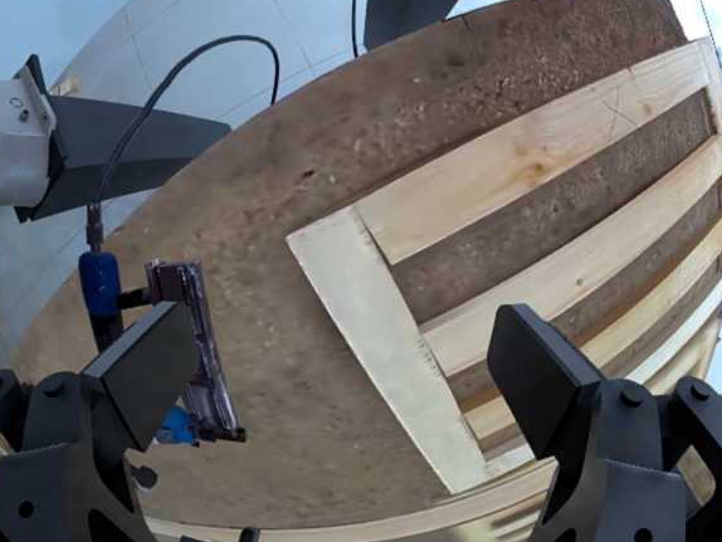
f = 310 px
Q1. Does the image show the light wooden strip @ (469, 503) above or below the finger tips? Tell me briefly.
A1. In the image, the light wooden strip @ (469, 503) is below the finger tips.

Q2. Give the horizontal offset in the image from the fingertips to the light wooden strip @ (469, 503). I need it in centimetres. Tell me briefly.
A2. Probably 11.7 cm to the right.

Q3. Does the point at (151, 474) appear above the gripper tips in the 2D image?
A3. No.

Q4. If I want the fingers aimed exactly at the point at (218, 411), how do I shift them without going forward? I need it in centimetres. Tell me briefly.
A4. Approximately 16.5 cm to the left and 24.5 cm down.

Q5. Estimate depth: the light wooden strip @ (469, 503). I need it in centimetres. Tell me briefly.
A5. Looks like 21.6 cm.

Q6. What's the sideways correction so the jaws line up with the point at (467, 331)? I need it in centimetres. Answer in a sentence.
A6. It comes to 12.7 cm to the right.

